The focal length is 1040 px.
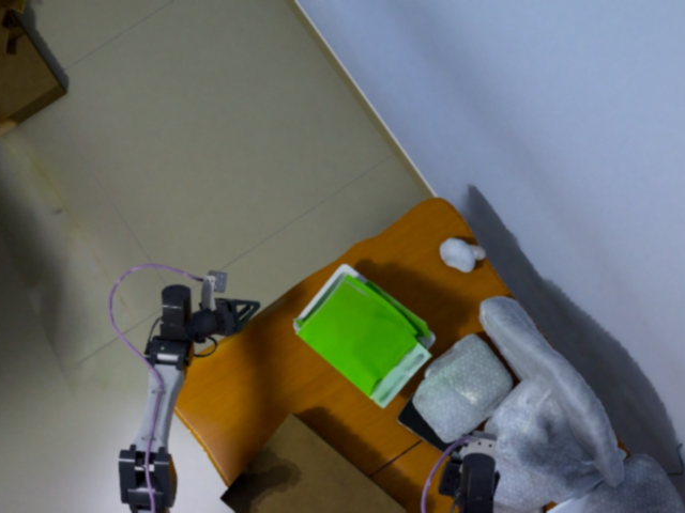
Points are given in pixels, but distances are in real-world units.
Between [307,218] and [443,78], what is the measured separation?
103.5 centimetres

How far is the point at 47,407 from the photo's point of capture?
305.1cm

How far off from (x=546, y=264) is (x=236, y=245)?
43.29 inches

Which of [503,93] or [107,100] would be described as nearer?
[503,93]

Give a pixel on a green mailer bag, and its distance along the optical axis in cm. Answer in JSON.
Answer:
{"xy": [379, 360], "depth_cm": 219.0}

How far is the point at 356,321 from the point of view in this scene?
2.180 m

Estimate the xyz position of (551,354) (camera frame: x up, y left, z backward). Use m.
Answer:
(-0.191, -0.408, -2.018)

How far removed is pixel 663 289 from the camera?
5.704ft

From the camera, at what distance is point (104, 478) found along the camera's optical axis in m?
3.012

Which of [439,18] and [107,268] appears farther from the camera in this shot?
[107,268]

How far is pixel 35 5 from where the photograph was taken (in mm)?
3263

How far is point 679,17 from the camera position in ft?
3.768

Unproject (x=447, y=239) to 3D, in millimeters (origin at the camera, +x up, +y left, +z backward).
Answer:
(37, -235, -2306)

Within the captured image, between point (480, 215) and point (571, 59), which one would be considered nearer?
point (571, 59)

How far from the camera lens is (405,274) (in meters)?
2.330

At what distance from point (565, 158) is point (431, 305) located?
62.9 centimetres

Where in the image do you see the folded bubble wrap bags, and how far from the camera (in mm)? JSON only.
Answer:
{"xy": [475, 395], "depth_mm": 2152}

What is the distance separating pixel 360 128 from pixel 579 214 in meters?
1.358

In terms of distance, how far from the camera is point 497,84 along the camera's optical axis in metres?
1.876
